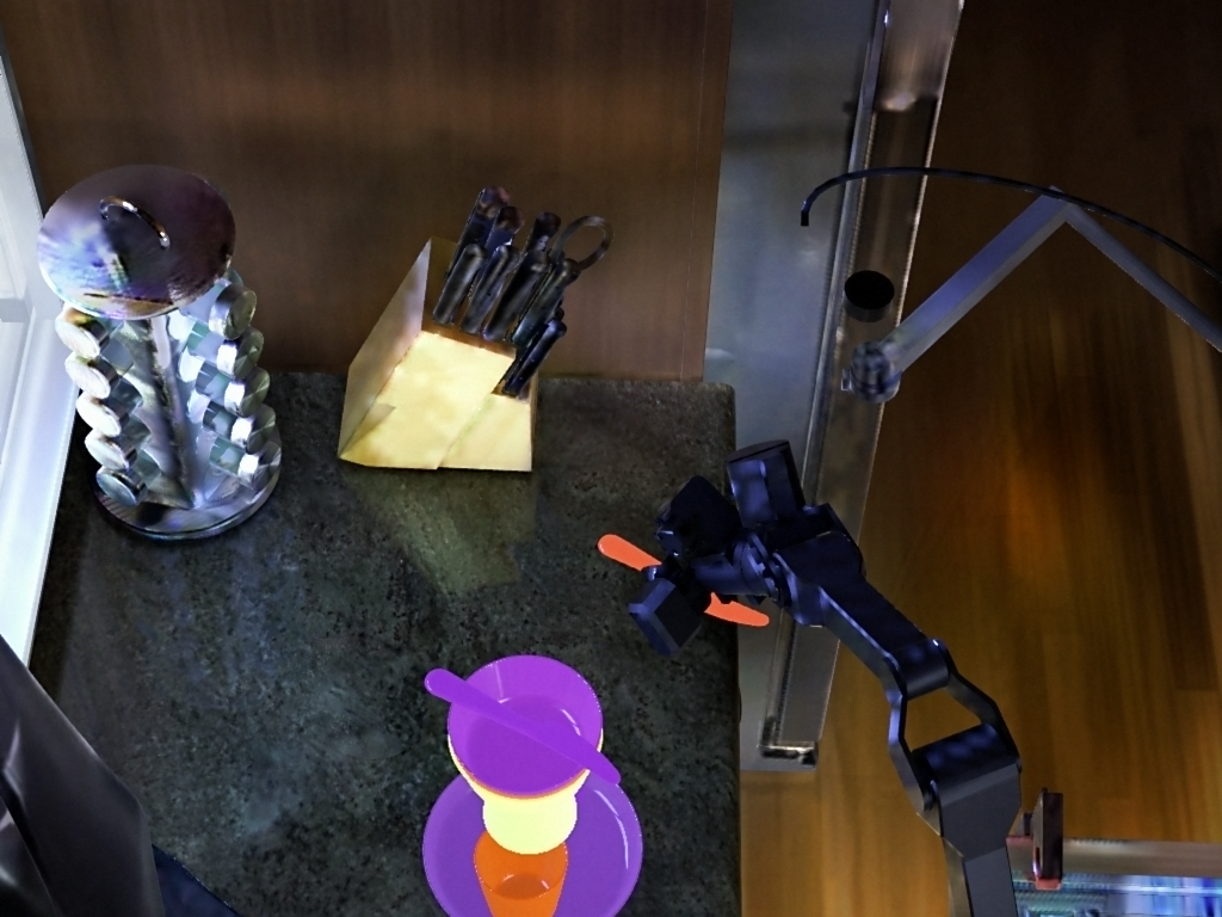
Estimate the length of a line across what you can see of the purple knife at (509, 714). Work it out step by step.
Physical size ≈ 16.6 cm
Endpoints: (428, 674), (616, 769)
Apparent size = √((616 - 428)² + (769 - 674)²) = 211 px
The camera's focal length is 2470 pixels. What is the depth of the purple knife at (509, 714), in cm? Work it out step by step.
Depth = focal length × physical size / apparent size = 2470 × 16.6 / 211 = 194.3 cm
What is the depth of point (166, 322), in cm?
205.0
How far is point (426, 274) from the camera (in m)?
2.184
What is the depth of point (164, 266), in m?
2.032
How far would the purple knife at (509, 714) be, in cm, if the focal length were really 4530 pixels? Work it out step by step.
Depth = focal length × physical size / apparent size = 4530 × 16.6 / 211 = 356.4 cm
